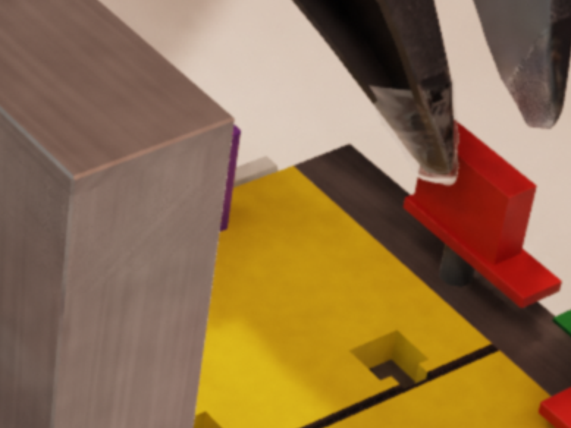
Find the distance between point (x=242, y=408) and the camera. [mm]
489 mm
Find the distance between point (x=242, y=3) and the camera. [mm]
700 mm
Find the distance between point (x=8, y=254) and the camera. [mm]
260 mm
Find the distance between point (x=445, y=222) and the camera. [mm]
532 mm
